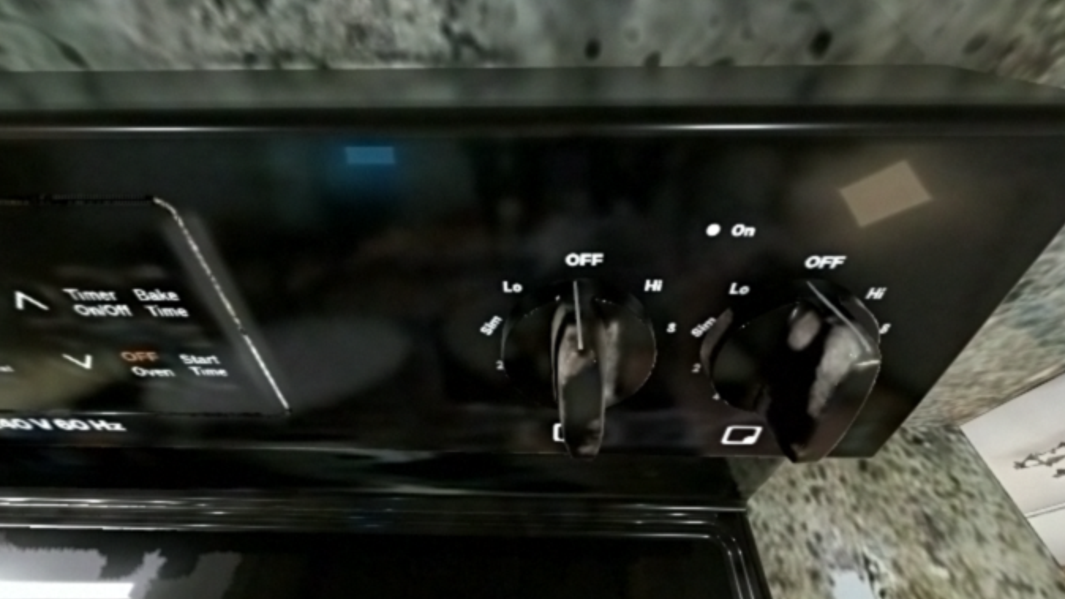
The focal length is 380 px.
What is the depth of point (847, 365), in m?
0.098
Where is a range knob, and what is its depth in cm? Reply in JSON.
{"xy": [811, 335], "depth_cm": 10.9}
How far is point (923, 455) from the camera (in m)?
0.387
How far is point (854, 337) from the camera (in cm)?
9.9
